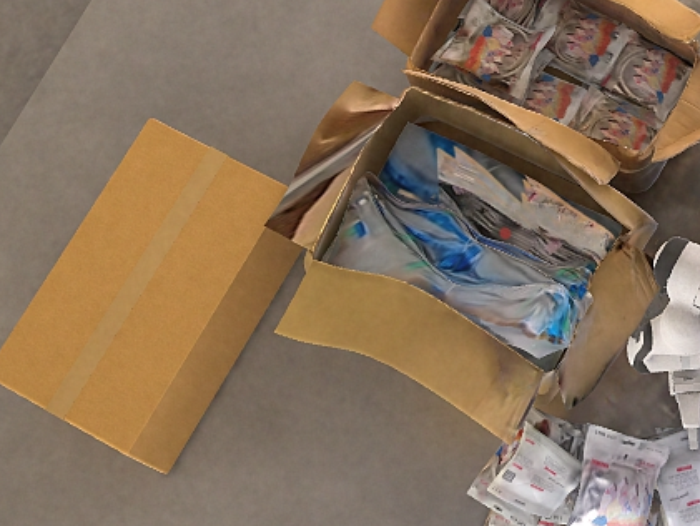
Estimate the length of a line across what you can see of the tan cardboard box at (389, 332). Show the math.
Physical size: about 59.5 cm
Endpoints: (298, 288), (533, 401)
Apparent size = sqrt((533 - 298)^2 + (401 - 288)^2) = 261 px
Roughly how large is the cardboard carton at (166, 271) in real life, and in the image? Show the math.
Physical size: about 69.7 cm
Endpoints: (74, 426), (234, 160)
Apparent size = sqrt((234 - 74)^2 + (426 - 160)^2) = 310 px
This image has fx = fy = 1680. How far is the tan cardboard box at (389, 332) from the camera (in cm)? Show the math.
Distance = focal length * physical size / apparent size = 1680 * 59.5 / 261 = 383.0 cm
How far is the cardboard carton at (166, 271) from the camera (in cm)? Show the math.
Distance = focal length * physical size / apparent size = 1680 * 69.7 / 310 = 377.7 cm
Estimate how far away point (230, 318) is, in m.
3.930
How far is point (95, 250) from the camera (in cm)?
390.4
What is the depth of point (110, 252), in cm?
389.9
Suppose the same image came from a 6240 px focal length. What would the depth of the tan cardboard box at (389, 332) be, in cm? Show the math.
Distance = focal length * physical size / apparent size = 6240 * 59.5 / 261 = 1422.5 cm
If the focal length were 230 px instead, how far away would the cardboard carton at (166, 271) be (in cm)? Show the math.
Distance = focal length * physical size / apparent size = 230 * 69.7 / 310 = 51.7 cm
